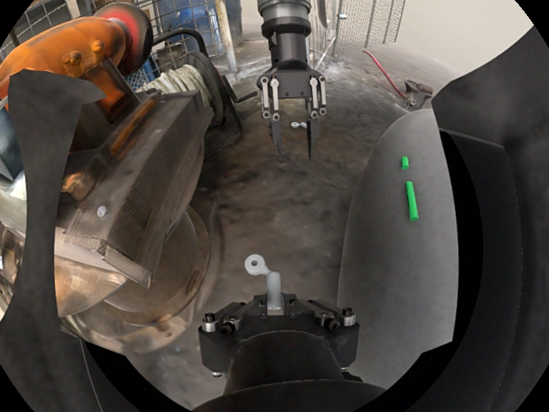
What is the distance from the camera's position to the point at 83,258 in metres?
0.129

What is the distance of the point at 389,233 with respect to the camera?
181 mm

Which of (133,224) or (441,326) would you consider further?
(133,224)

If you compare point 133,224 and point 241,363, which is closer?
point 241,363

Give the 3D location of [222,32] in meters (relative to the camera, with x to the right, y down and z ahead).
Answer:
(-0.211, -0.704, 0.673)

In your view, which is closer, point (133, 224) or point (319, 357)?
point (319, 357)

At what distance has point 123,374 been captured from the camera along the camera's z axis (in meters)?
0.009

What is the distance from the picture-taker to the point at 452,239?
0.131 meters

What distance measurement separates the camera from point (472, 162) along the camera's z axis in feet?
0.037

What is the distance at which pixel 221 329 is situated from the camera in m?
0.101

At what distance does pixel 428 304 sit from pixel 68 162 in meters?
0.322

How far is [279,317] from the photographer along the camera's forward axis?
0.417ft

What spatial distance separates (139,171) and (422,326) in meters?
0.245

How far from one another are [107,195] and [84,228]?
32mm

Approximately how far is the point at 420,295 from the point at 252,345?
128mm

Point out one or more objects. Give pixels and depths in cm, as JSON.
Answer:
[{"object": "white connector", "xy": [273, 286], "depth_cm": 21.2}, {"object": "wire mesh panel", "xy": [230, 51], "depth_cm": 74.6}, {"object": "cable reel", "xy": [201, 74], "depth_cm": 46.4}]

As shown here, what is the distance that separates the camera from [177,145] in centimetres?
21.3

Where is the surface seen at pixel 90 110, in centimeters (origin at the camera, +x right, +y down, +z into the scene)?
(-16.2, -8.4, 13.1)
